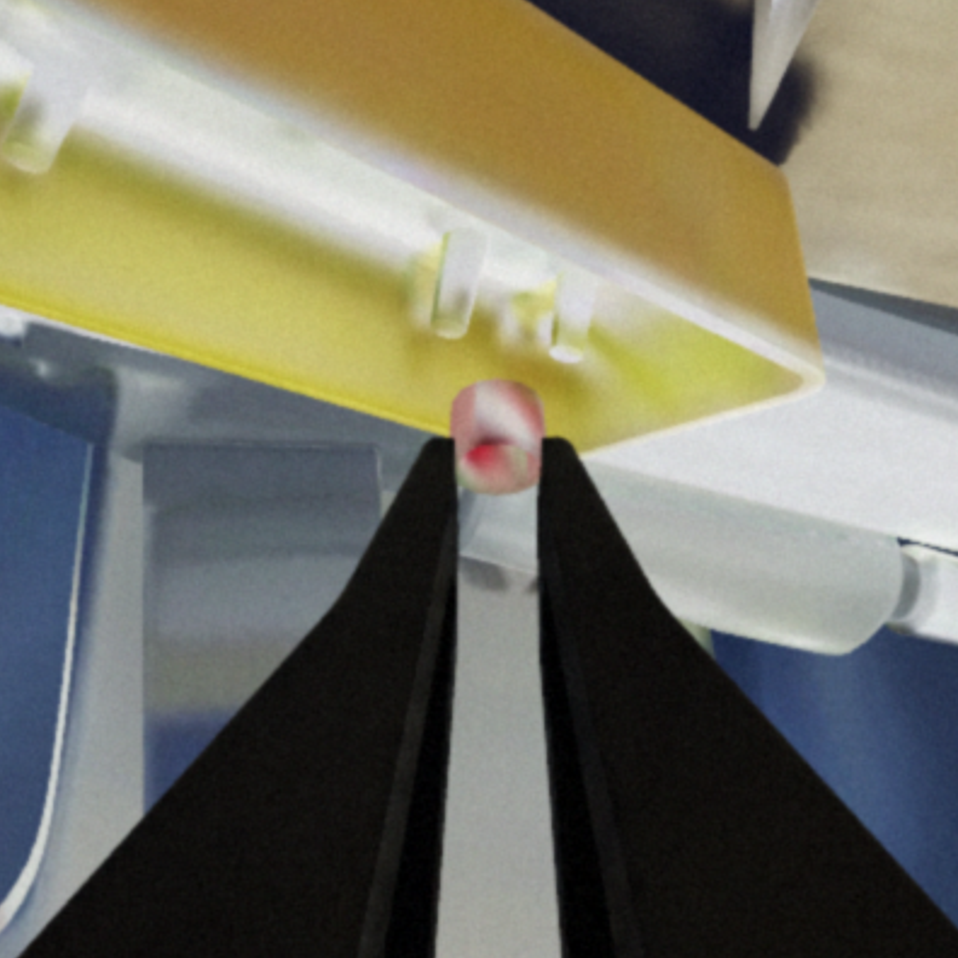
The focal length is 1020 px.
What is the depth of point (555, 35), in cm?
10.8
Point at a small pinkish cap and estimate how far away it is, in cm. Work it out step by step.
Pixel: (497, 407)
Edge pixels: (498, 377), (498, 495)
Size in pixels = 495 − 377 = 118 px
Physical size ≈ 1.4 cm
Distance from the camera = focal length × physical size / size in pixels = 1020 × 1.4 / 118 = 12.1 cm
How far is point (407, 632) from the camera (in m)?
0.079
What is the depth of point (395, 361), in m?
0.149
